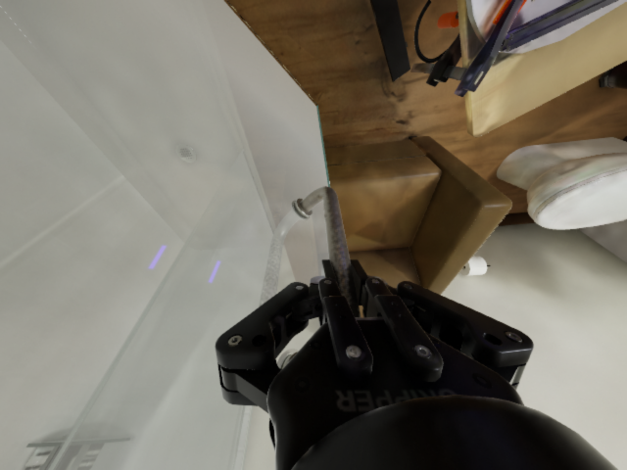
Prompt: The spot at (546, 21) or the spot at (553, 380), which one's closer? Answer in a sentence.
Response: Between the spot at (553, 380) and the spot at (546, 21), the one closer to the camera is the spot at (546, 21).

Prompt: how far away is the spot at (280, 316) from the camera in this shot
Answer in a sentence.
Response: The range from the camera to the spot at (280, 316) is 9.5 cm.

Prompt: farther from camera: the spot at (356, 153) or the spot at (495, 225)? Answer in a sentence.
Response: Of the spot at (356, 153) and the spot at (495, 225), the more distant from the viewpoint is the spot at (356, 153).

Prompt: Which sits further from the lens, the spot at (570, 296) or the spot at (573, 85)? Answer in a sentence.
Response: Measured from the camera, the farther of the spot at (573, 85) and the spot at (570, 296) is the spot at (570, 296).

